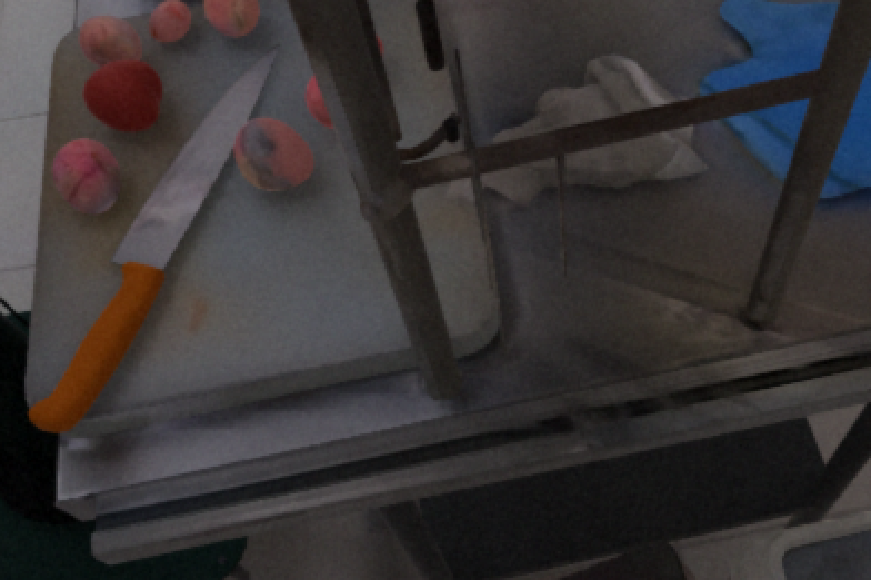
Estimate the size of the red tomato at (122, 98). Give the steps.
True size ≈ 5.4 cm
Edge pixels: (122, 60), (122, 131)
Size in pixels = 131 - 60 = 71 px
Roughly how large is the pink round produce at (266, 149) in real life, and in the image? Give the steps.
True size ≈ 6.0 cm
Edge pixels: (242, 125), (300, 184)
Size in pixels = sqrt((300 - 242)^2 + (184 - 125)^2) = 83 px
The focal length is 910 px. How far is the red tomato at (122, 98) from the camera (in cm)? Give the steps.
Depth = focal length * true size / size in pixels = 910 * 5.4 / 71 = 69.2 cm
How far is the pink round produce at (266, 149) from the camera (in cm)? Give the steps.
Depth = focal length * true size / size in pixels = 910 * 6.0 / 83 = 65.8 cm
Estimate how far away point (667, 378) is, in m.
0.642
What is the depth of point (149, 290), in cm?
65.8
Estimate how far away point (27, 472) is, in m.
1.317
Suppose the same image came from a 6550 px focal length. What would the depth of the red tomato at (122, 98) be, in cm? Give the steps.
Depth = focal length * true size / size in pixels = 6550 * 5.4 / 71 = 498.2 cm
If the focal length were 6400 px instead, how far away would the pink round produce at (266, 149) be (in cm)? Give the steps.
Depth = focal length * true size / size in pixels = 6400 * 6.0 / 83 = 462.7 cm
